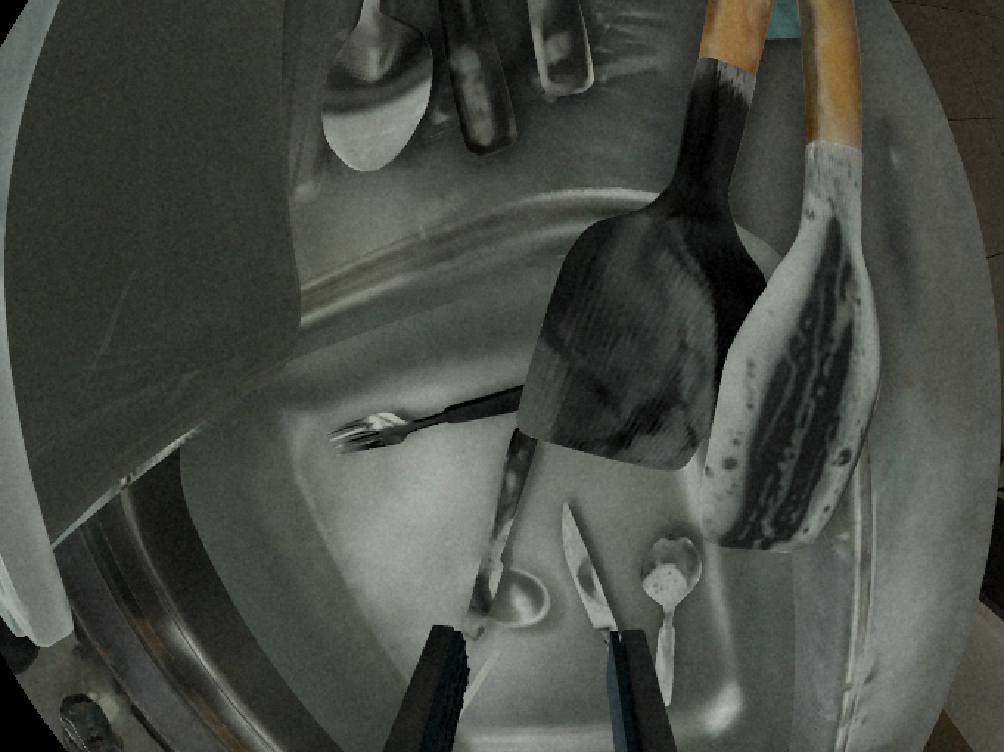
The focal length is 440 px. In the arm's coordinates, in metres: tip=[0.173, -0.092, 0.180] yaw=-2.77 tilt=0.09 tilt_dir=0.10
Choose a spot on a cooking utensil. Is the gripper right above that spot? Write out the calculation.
Cooking utensil: at (793, 457)
Spot straight below the gripper: (573, 452)
Offset right in the image ≈ 0.073 m
Offset up in the image ≈ 0.049 m
Image right, in the arm's axes = (cos(yaw), sin(yaw)) = (cos(-2.77), sin(-2.77)) = (-0.932, -0.363)
Image up, in the arm's axes = (-sin(yaw), cos(yaw)) = (0.363, -0.932)
Move = offset right × image right + offset up × image up = 0.073 × (-0.932, -0.363) + 0.049 × (0.363, -0.932) = (-0.050, -0.072) m
New position = tip + move = (0.173, -0.092) + (-0.050, -0.072) = (0.123, -0.164) m
Distance to move = √((-0.050)² + (-0.072)²) = 0.088 m
Lined up (within 0.02 m)? 0.088 ≥ 0.02, so no
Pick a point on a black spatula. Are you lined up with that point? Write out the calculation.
Black spatula: at (621, 363)
Spot straight below the gripper: (573, 452)
Offset right in the image ≈ 0.021 m
Offset up in the image ≈ 0.075 m
Image right, in the arm's axes = (cos(yaw), sin(yaw)) = (cos(-2.77), sin(-2.77)) = (-0.932, -0.363)
Image up, in the arm's axes = (-sin(yaw), cos(yaw)) = (0.363, -0.932)
Move = offset right × image right + offset up × image up = 0.021 × (-0.932, -0.363) + 0.075 × (0.363, -0.932) = (0.008, -0.078) m
New position = tip + move = (0.173, -0.092) + (0.008, -0.078) = (0.181, -0.170) m
Distance to move = √(0.008² + (-0.078)²) = 0.078 m
Lined up (within 0.02 m)? 0.078 ≥ 0.02, so no
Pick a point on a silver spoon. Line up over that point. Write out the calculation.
Silver spoon: at (366, 98)
Spot straight below the gripper: (573, 452)
Offset right in the image ≈ -0.062 m
Offset up in the image ≈ 0.163 m
Image right, in the arm's axes = (cos(yaw), sin(yaw)) = (cos(-2.77), sin(-2.77)) = (-0.932, -0.363)
Image up, in the arm's axes = (-sin(yaw), cos(yaw)) = (0.363, -0.932)
Move = offset right × image right + offset up × image up = -0.062 × (-0.932, -0.363) + 0.163 × (0.363, -0.932) = (0.117, -0.129) m
New position = tip + move = (0.173, -0.092) + (0.117, -0.129) = (0.290, -0.221) m
Distance to move = √(0.117² + (-0.129)²) = 0.174 m
Lined up before the move (within 0.02 m)? 0.174 ≥ 0.02, so no
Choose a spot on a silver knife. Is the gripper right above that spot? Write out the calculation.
Silver knife: at (487, 572)
Spot straight below the gripper: (573, 452)
Offset right in the image ≈ -0.059 m
Offset up in the image ≈ -0.091 m
Image right, in the arm's axes = (cos(yaw), sin(yaw)) = (cos(-2.77), sin(-2.77)) = (-0.932, -0.363)
Image up, in the arm's axes = (-sin(yaw), cos(yaw)) = (0.363, -0.932)
Move = offset right × image right + offset up × image up = -0.059 × (-0.932, -0.363) + (-0.091) × (0.363, -0.932) = (0.022, 0.106) m
New position = tip + move = (0.173, -0.092) + (0.022, 0.106) = (0.195, 0.014) m
Distance to move = √(0.022² + 0.106²) = 0.108 m
Lined up (within 0.02 m)? 0.108 ≥ 0.02, so no
